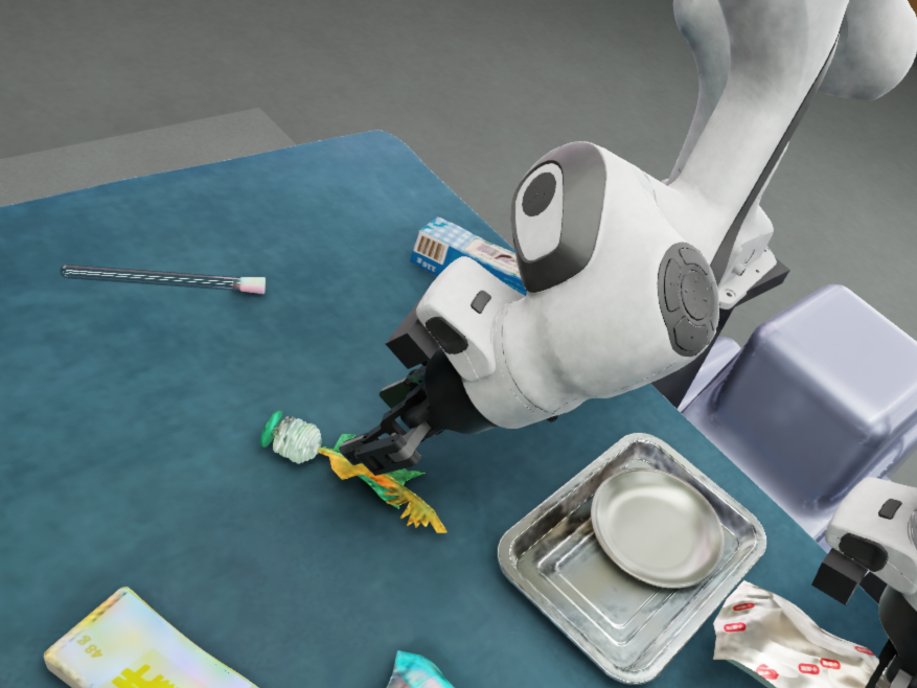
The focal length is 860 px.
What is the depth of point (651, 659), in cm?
73.5
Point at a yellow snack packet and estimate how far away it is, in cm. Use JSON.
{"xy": [191, 685], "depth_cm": 62.9}
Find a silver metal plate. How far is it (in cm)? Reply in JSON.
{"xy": [649, 528], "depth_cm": 84.8}
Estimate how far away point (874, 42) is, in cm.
83.8
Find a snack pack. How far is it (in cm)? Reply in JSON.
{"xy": [827, 667], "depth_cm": 67.7}
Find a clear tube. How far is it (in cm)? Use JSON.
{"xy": [102, 274], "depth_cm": 88.3}
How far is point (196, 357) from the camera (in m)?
0.858
